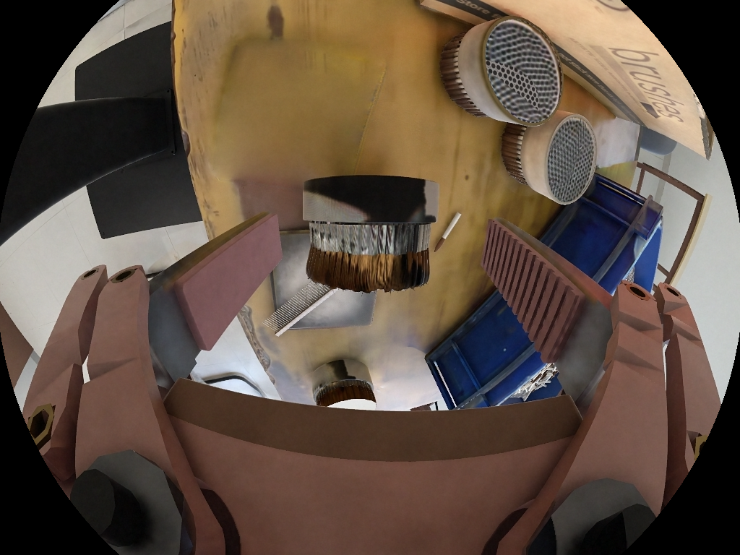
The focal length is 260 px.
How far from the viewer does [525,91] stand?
116 mm

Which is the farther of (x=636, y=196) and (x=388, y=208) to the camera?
(x=636, y=196)

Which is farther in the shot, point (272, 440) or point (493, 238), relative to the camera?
point (493, 238)

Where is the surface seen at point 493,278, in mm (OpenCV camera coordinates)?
(44, 0, 85)

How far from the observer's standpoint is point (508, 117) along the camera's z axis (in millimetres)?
128

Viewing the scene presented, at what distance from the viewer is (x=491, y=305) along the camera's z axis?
0.996ft

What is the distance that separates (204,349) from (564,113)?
10.08 inches

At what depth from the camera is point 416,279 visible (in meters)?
0.148

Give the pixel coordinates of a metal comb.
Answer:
(287, 326)

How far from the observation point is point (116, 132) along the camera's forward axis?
9.39 inches

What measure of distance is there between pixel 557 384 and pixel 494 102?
0.509 m

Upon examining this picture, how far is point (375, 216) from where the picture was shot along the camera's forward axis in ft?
0.403

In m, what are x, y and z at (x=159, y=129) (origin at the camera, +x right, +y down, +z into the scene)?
(-0.481, -0.337, 0.379)

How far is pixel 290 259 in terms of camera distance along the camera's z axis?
0.707 feet

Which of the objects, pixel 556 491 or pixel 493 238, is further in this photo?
pixel 493 238

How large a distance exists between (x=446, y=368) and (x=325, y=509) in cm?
34.2

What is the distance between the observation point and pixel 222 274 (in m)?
0.059
